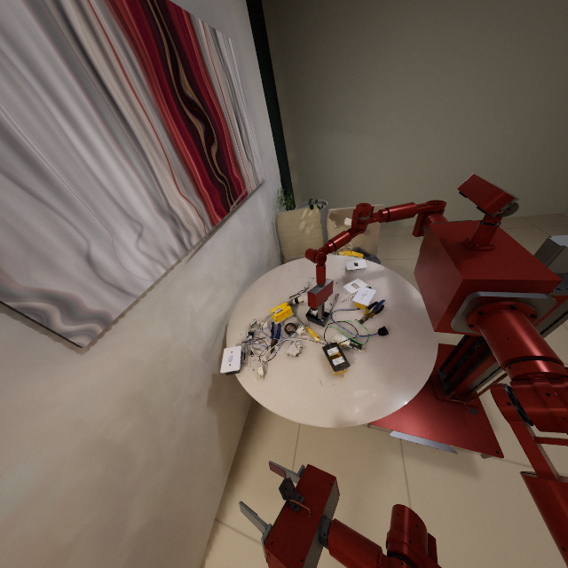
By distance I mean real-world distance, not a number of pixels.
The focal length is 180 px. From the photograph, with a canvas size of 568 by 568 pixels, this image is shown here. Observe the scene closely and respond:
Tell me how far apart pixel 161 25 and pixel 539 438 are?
1618 millimetres

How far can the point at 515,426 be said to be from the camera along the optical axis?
328 millimetres

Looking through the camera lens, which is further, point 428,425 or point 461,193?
point 428,425

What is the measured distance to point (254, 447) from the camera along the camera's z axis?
1240 mm

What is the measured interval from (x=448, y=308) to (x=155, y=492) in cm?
123.1

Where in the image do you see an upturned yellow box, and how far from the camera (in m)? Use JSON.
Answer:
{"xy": [282, 311], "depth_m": 0.974}

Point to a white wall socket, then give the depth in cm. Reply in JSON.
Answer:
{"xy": [364, 297], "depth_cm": 93.8}

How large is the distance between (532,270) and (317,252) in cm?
57.3

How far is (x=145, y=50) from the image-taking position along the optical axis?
25.94 inches

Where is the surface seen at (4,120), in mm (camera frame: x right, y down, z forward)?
(-583, -342, 383)

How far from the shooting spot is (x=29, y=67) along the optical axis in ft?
1.357

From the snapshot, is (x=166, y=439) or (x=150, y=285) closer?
(x=150, y=285)

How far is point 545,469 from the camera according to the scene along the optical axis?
0.961 ft

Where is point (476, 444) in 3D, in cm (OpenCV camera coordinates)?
(91.2, 76.1, 87.1)

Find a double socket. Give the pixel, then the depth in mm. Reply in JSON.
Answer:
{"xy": [337, 359], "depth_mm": 735}

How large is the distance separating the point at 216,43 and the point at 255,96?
566mm

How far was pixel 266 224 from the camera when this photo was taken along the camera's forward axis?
176.3 centimetres

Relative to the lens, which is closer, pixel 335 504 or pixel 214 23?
pixel 335 504

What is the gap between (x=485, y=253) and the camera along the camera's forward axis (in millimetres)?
495

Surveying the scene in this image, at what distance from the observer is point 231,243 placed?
47.30 inches
